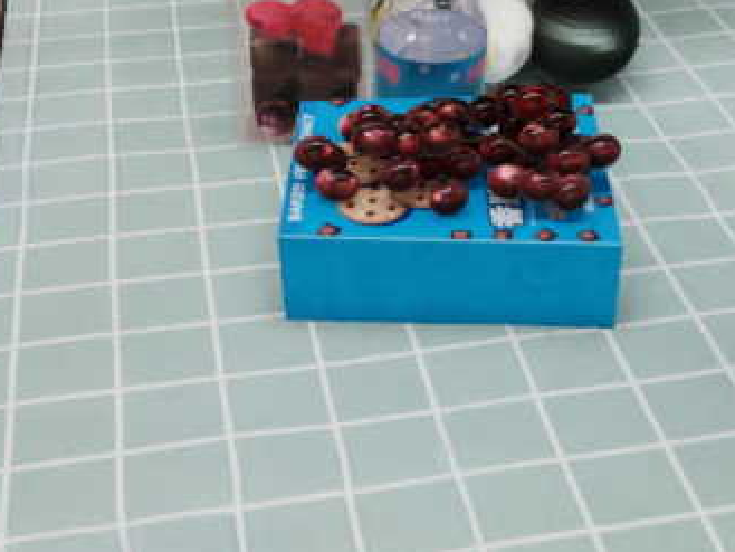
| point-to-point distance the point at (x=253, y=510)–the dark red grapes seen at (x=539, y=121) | 22.8 cm |
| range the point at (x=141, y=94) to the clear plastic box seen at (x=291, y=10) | 15.1 cm |
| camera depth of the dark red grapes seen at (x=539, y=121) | 55.4 cm |
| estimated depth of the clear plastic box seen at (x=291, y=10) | 63.6 cm |
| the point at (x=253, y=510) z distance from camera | 48.8 cm |
